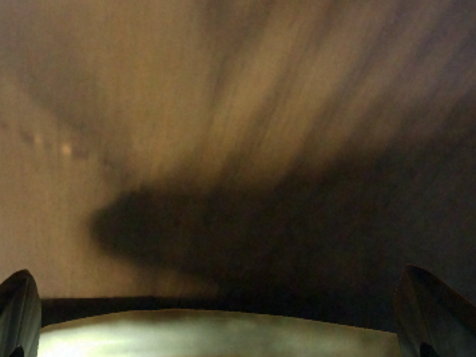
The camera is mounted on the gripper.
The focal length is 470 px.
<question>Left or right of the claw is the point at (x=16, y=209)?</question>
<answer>left</answer>
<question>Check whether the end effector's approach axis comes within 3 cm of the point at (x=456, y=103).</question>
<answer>no</answer>
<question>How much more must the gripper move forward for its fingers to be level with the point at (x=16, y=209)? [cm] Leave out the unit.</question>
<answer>1.5</answer>
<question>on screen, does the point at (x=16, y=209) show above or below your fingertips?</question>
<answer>above</answer>
